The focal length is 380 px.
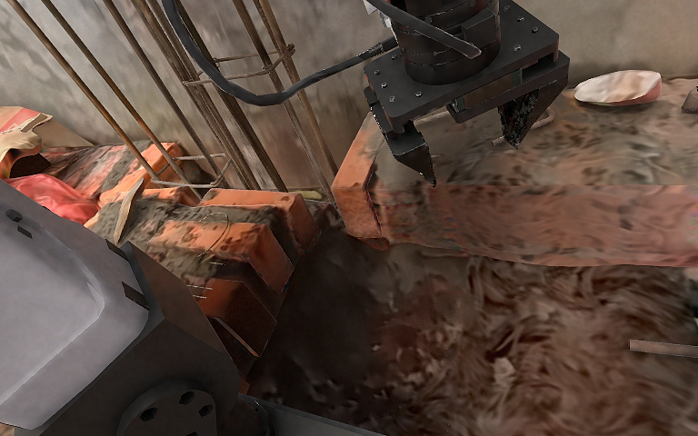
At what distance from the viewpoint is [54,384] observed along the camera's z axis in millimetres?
125

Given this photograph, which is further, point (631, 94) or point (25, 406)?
point (631, 94)

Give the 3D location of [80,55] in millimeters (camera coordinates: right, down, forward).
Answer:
(-460, -278, 654)

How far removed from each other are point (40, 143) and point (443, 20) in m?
0.787

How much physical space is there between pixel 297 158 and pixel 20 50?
54.6 centimetres

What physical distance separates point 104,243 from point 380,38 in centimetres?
40.6

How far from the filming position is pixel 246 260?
387 millimetres

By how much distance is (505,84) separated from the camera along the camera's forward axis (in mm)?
219

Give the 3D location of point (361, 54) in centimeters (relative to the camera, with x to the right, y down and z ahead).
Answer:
(1.0, -12.7, 29.8)

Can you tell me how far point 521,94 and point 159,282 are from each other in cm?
22.0

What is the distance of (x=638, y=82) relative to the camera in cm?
36.2

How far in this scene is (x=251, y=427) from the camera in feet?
0.727

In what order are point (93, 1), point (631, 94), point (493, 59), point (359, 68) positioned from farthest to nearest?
point (93, 1) > point (359, 68) > point (631, 94) > point (493, 59)

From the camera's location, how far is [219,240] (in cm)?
40.8

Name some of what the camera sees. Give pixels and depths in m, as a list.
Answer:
- rusty steel rebar cage (253, 35): 0.414 m

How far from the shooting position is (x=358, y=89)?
1.732 feet

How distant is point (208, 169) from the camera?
0.787m

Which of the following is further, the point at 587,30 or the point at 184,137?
the point at 184,137
